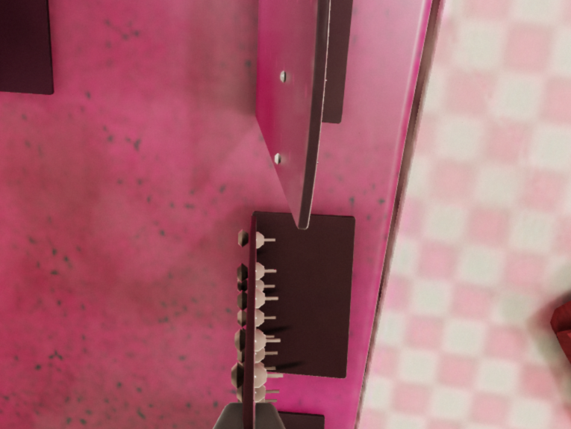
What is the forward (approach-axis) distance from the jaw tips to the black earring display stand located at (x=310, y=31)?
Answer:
1.0 cm in the pointing direction.
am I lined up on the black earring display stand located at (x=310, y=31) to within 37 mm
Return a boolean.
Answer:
false
